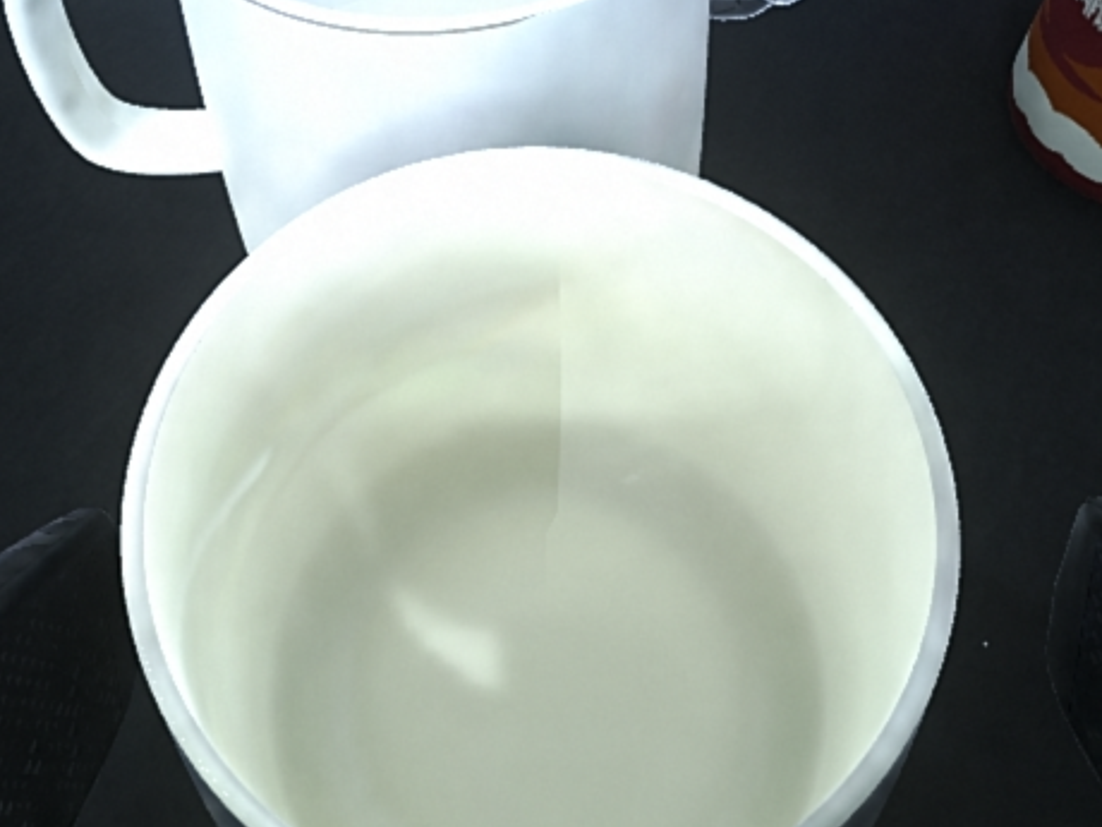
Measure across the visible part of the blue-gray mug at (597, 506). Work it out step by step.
Actual size ≈ 7.9 cm
Edges: (122, 506), (957, 506)
Size in pixels = 957 − 122 = 835 px
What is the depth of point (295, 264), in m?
0.123
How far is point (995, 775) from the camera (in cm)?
16.8
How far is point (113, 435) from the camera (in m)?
0.205
